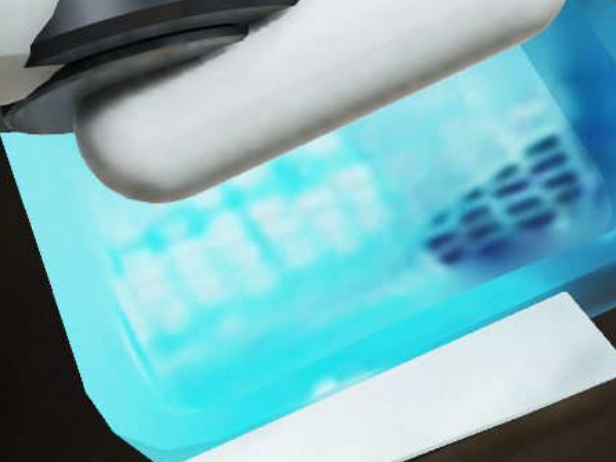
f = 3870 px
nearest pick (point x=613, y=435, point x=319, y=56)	Point x=319, y=56
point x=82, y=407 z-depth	1.6 m
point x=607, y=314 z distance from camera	1.6 m
